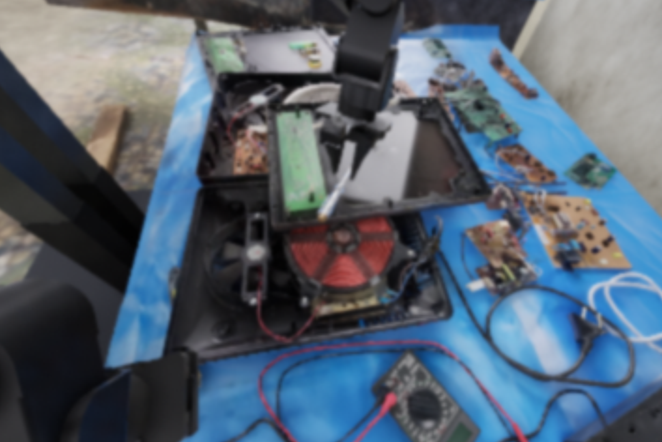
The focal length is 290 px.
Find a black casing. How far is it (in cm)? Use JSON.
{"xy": [444, 175], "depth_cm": 54.3}
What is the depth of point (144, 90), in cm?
171.2
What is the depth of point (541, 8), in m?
1.741
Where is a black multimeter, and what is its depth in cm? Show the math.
Location: (436, 433)
Edge pixels: (405, 436), (451, 397)
Apparent size = sqrt((451 - 405)^2 + (436 - 397)^2) = 60 px
Actual size: about 7.1 cm
Distance from the camera = focal length * actual size / apparent size = 290 * 7.1 / 60 = 34.3 cm
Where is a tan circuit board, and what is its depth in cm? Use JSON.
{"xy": [580, 238], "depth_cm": 57.7}
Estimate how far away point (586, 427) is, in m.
0.384
